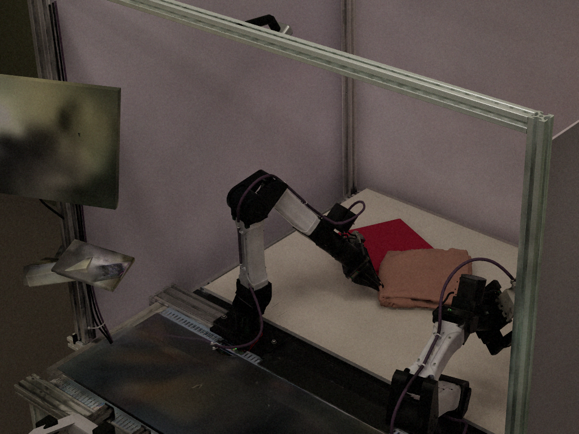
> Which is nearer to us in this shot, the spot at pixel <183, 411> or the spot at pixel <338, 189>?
The spot at pixel <183, 411> sits closer.
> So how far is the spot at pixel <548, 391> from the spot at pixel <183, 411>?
roughly 0.93 meters
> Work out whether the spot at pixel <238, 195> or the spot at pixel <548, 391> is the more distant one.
It's the spot at pixel <238, 195>.
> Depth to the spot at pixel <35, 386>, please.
It's about 3.00 meters away.
